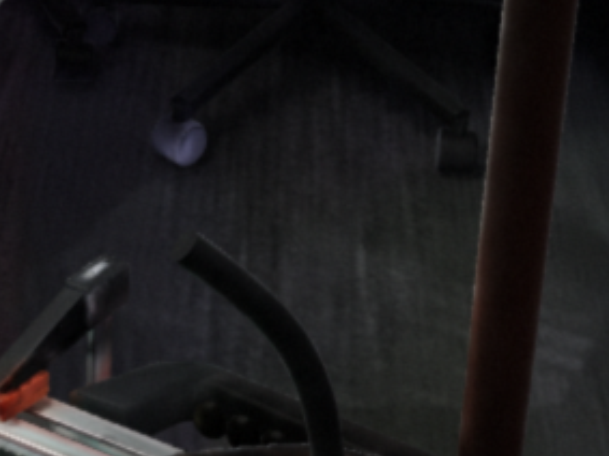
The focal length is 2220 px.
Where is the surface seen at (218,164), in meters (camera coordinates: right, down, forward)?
(-0.115, -0.085, 2.988)

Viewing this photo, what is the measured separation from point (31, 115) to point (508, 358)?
2258mm

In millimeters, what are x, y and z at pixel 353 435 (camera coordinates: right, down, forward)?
(23, 97, 1041)

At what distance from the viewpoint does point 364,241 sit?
2.837 meters

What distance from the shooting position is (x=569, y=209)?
2.952m

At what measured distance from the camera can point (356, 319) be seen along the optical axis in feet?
8.771

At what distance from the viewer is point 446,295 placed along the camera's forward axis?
2.737 metres

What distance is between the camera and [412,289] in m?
2.744

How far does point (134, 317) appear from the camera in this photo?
2.642 m

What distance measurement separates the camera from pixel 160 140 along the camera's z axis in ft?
9.710

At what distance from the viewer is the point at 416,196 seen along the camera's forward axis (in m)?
2.951

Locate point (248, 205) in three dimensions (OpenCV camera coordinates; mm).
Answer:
(-73, -29, 2897)

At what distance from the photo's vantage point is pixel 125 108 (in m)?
3.111
